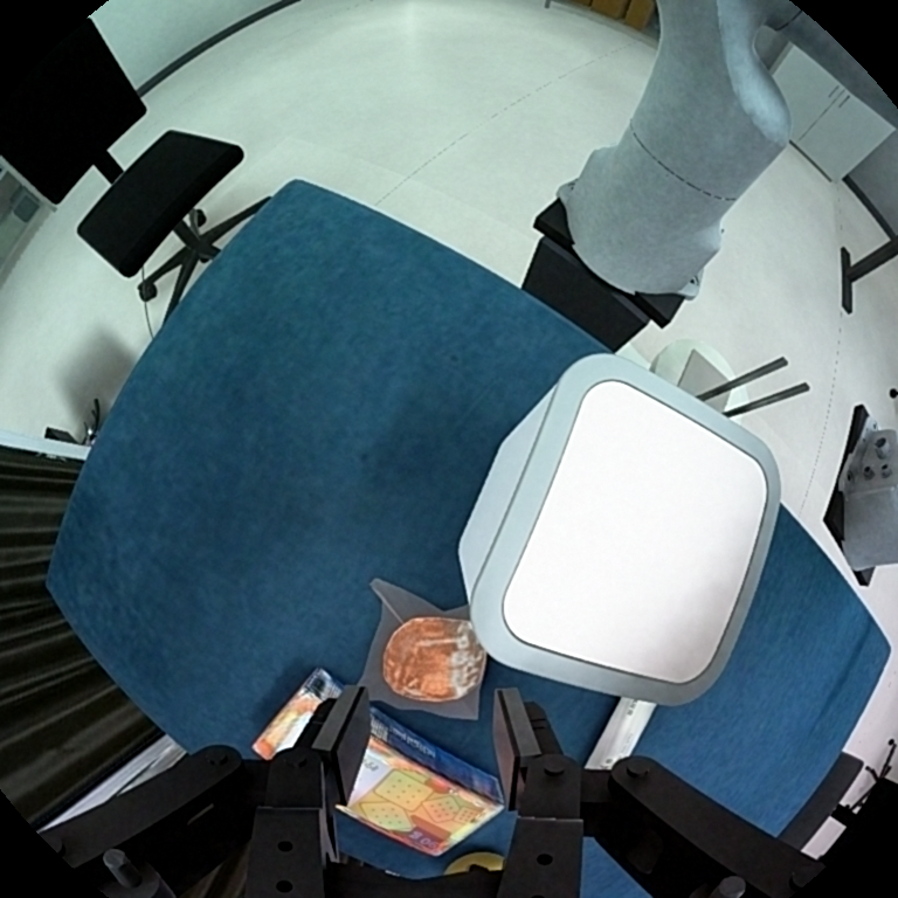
How much distance separates the camera from the brown bread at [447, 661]?
26.8 centimeters.
How much distance separates the camera from the white bin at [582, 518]?
14.6 centimeters.
How much distance separates the camera from pixel [420, 685]?
26.4 centimeters.
How much distance separates the camera from pixel [455, 501]?
31.1 centimeters.
How much distance separates the camera from pixel [447, 669]?
26.6 centimeters.
Which side would I find the white bin on relative to my fingers, left or right?
Right.
Q: lateral offset of the brown bread from the end effector's fingertips.
Right: 0.4 centimeters.
